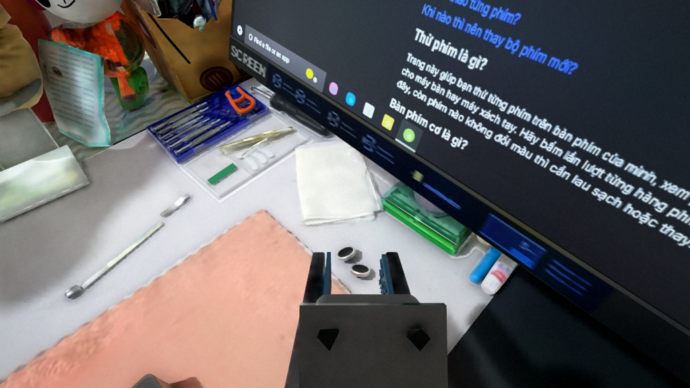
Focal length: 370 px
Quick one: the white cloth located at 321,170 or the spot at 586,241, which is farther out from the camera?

The white cloth located at 321,170.

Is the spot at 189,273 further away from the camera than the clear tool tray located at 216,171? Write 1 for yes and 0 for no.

0

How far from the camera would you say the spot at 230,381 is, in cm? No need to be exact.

25 centimeters.

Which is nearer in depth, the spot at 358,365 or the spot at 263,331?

The spot at 358,365.

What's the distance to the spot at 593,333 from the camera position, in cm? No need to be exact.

27 centimeters.

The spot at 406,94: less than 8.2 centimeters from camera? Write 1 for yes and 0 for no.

0

